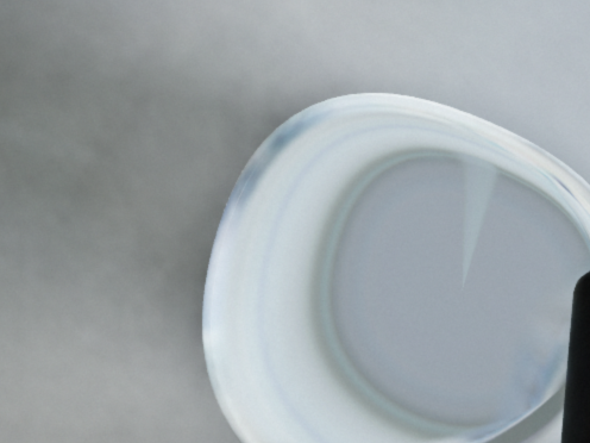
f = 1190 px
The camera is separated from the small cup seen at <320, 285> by 16.0 centimeters.
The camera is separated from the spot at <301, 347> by 15.1 centimeters.
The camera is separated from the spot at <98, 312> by 18.0 centimeters.
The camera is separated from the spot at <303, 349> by 15.1 centimeters.
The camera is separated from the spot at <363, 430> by 14.8 centimeters.
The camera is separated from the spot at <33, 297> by 18.3 centimeters.
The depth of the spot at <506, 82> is 16.4 centimeters.
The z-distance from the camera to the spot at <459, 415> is 16.2 centimeters.
